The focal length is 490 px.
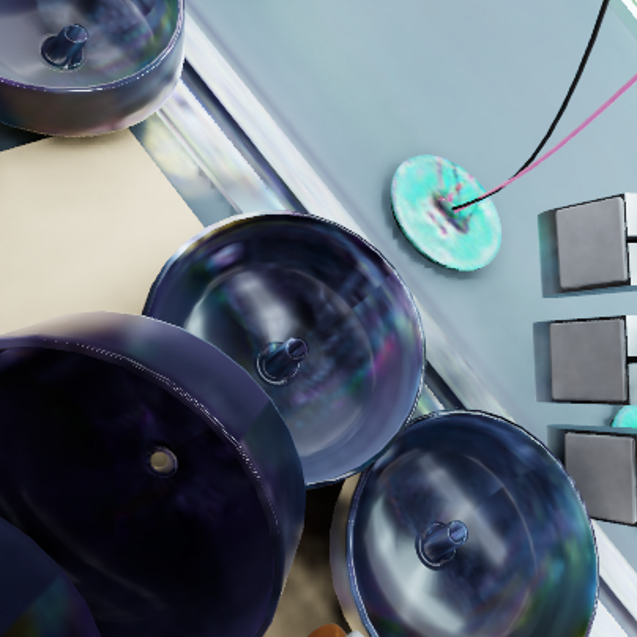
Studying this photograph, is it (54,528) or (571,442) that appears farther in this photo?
(571,442)

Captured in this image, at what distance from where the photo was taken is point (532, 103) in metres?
0.292

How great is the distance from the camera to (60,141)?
163mm

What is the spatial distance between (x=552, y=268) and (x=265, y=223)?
96 millimetres

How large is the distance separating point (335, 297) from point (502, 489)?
8.6cm

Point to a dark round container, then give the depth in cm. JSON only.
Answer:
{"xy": [467, 599], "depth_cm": 14.3}

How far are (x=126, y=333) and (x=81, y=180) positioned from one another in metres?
0.095

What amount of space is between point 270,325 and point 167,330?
0.218 ft

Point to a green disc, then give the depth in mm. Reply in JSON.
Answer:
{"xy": [459, 224], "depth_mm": 220}

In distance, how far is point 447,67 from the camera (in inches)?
10.69

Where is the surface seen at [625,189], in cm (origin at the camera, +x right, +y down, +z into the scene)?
(19.4, -8.0, 29.7)

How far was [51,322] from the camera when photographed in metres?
0.091

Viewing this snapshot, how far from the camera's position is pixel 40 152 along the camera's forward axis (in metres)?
0.159

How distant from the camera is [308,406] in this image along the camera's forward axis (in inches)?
5.98

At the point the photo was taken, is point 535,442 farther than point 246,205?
No

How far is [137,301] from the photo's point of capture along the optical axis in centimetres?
15.1

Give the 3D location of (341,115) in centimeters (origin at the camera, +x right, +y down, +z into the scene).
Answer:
(1.1, -9.0, 22.6)

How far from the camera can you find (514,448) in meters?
0.150

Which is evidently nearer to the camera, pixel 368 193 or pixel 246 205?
pixel 246 205
